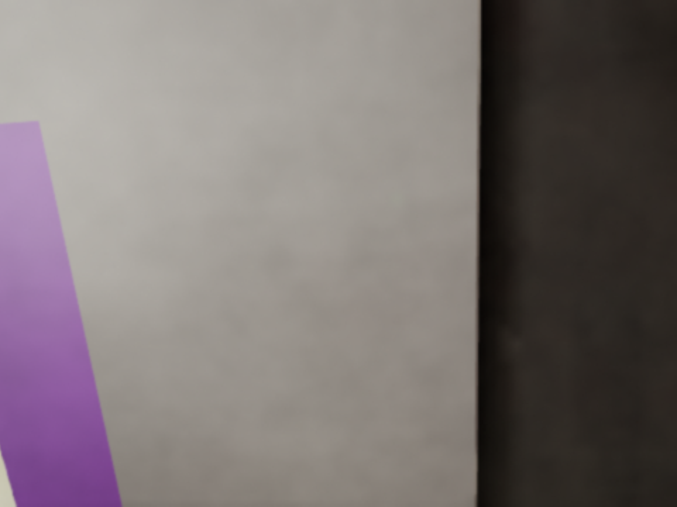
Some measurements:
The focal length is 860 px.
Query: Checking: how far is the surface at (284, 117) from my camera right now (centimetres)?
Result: approximately 6.7 centimetres
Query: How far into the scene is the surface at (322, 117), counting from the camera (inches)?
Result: approximately 2.6 inches
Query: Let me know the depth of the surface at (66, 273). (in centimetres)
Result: approximately 7.1 centimetres
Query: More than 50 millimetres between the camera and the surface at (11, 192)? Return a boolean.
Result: true
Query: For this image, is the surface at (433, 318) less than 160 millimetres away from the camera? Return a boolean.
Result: true
